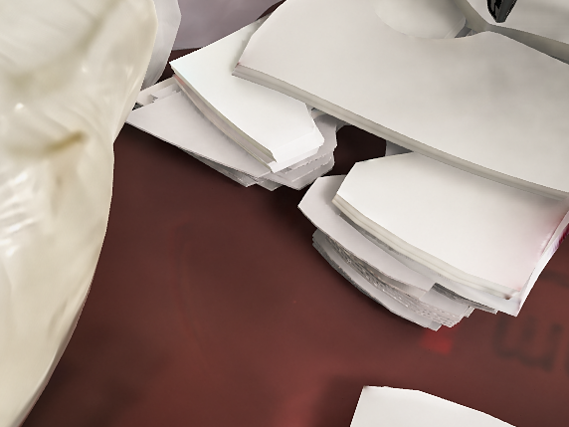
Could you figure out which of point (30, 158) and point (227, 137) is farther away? Point (227, 137) is further.
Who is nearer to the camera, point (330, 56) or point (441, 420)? The nearer one is point (441, 420).
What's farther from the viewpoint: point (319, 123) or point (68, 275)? Point (319, 123).
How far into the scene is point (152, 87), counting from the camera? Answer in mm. 546 millimeters, roughly.
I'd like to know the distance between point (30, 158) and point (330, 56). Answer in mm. 204 millimeters
